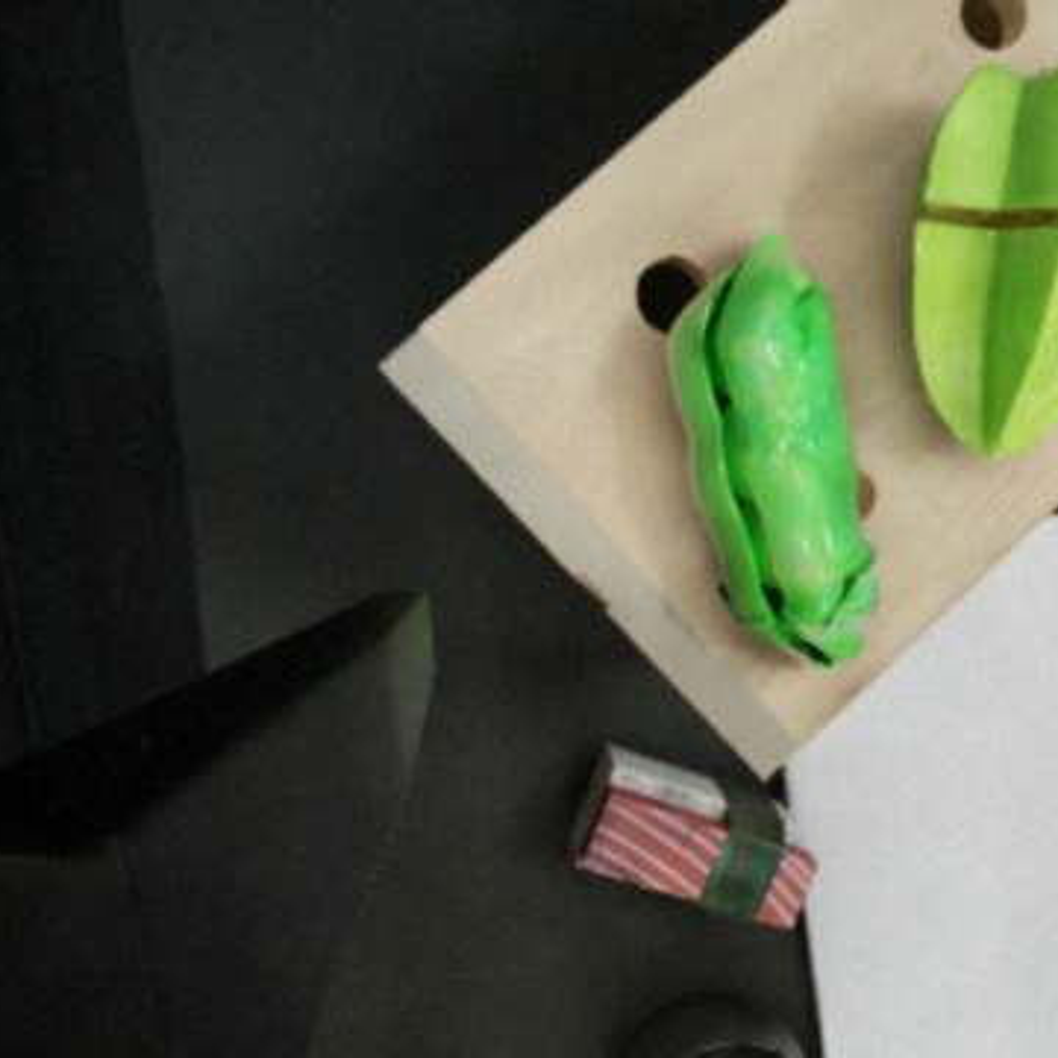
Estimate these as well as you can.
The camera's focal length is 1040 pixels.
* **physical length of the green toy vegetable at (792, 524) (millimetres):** 85
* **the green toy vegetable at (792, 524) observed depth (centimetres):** 20.4
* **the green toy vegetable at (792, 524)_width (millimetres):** 25
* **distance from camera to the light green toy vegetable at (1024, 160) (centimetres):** 19.7
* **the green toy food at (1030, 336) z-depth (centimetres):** 19.8
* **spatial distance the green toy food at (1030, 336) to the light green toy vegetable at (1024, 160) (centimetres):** 3.3
